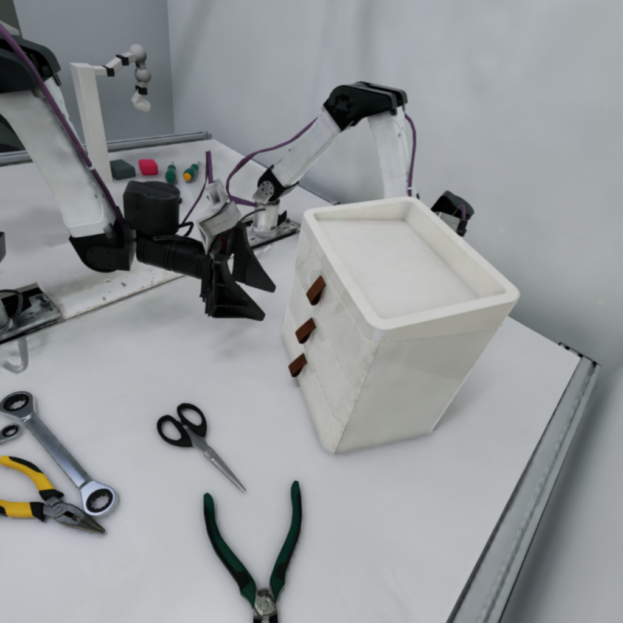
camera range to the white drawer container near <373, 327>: 41.2 centimeters
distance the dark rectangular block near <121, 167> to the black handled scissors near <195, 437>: 89.5 centimeters
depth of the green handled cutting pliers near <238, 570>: 43.0 centimeters
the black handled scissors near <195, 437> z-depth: 55.0 centimeters
